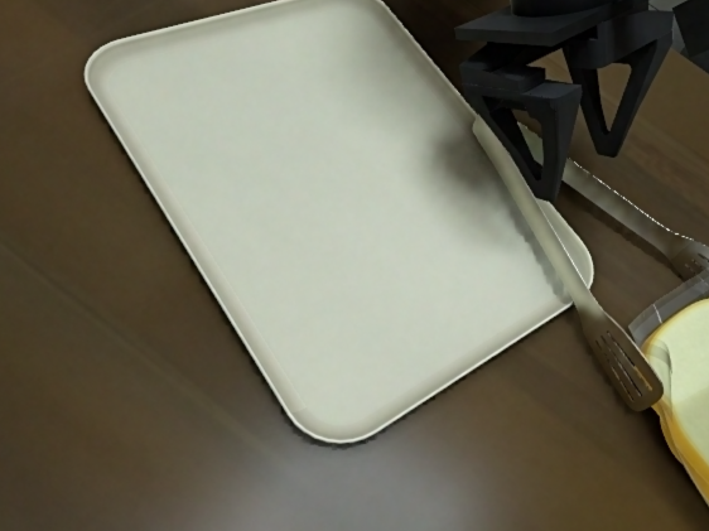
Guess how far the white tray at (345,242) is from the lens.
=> The camera's distance to the white tray at (345,242) comes out to 37.7 cm.
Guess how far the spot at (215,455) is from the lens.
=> The camera's distance to the spot at (215,455) comes out to 31.2 cm.
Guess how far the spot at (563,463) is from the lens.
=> The camera's distance to the spot at (563,463) comes out to 32.3 cm.
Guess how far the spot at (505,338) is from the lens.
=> The camera's distance to the spot at (505,338) comes out to 35.3 cm.
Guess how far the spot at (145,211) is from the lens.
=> The camera's distance to the spot at (145,211) comes out to 37.8 cm.
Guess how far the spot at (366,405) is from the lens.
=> The camera's distance to the spot at (366,405) comes out to 32.8 cm.
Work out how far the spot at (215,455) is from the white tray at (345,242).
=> distance from the spot at (215,455) to the white tray at (345,242) is roughly 14.4 cm
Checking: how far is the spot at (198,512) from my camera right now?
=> Seen from the camera, the spot at (198,512) lies at a depth of 29.9 cm.
